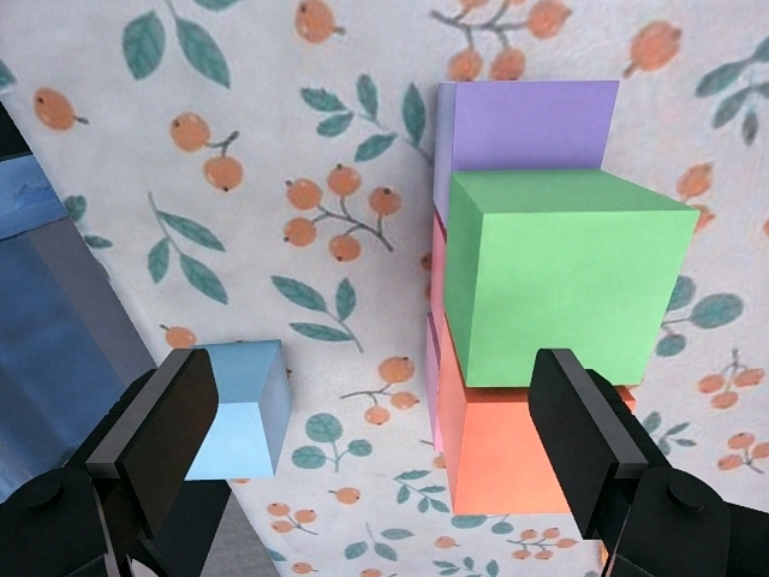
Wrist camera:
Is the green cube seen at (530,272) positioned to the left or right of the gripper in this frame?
right
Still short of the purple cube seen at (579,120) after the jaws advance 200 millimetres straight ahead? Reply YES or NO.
NO.
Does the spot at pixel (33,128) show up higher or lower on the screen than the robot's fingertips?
Higher.
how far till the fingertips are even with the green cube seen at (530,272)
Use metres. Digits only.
0.034
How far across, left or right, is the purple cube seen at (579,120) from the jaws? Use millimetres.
right by 90
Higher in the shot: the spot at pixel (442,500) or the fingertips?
The fingertips.
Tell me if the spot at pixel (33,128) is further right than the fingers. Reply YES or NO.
NO.
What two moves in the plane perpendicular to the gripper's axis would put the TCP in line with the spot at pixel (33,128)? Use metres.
left by 0.209, up by 0.043
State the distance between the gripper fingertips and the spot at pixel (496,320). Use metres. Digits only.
0.056
